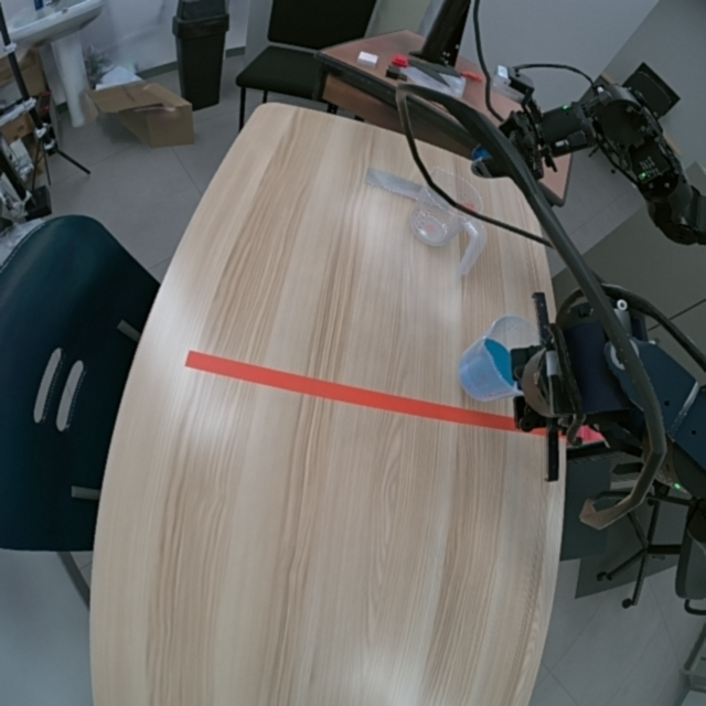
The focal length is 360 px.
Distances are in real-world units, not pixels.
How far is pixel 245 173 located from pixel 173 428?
0.384 meters

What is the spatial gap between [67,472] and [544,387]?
590 mm

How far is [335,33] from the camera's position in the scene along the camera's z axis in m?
1.061

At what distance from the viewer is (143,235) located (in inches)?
47.09

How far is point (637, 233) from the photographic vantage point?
924 mm

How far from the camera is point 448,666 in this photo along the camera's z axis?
31.3 centimetres

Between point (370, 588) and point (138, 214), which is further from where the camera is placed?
point (138, 214)

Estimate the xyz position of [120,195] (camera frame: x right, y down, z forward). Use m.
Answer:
(-1.023, -0.693, 1.227)

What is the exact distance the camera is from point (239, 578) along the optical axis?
30.6 centimetres

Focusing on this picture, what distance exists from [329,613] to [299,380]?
0.269m

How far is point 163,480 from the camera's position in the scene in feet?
1.055

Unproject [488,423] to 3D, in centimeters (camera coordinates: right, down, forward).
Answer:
(17.9, 9.3, 44.1)

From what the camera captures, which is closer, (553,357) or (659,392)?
(659,392)

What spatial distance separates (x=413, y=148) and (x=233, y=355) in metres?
0.285

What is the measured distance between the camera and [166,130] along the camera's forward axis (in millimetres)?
1284

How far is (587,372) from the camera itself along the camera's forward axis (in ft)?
0.493

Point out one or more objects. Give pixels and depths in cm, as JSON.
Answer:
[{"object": "flat grey metal utensil", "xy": [402, 183], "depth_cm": 55.2}]

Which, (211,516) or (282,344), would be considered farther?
(282,344)
